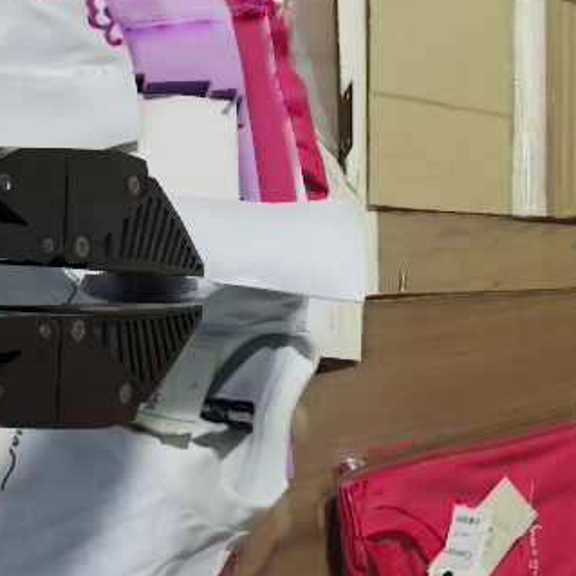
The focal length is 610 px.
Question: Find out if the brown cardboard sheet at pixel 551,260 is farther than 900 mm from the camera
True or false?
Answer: False.

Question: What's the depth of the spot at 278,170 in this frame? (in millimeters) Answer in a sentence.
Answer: The camera sees the spot at 278,170 at a depth of 391 mm.

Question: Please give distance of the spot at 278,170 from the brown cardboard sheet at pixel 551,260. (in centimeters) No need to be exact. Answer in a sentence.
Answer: The straight-line distance between the spot at 278,170 and the brown cardboard sheet at pixel 551,260 is 26 cm.

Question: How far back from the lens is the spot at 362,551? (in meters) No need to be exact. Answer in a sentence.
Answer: Looking through the camera, the spot at 362,551 is about 0.42 m away.

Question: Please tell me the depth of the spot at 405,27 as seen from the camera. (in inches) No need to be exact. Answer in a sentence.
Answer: The camera is separated from the spot at 405,27 by 18 in.

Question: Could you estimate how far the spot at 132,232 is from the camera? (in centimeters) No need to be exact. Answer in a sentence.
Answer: From where the picture was taken, the spot at 132,232 is about 17 cm away.

